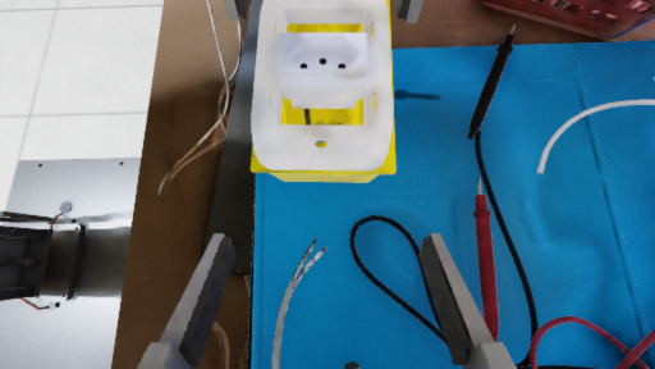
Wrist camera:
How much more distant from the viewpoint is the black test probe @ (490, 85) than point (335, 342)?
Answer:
1.0 inches.
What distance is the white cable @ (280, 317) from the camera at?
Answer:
6.3 inches.
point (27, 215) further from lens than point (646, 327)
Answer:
Yes.
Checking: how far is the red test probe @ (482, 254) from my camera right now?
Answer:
6.4 inches.
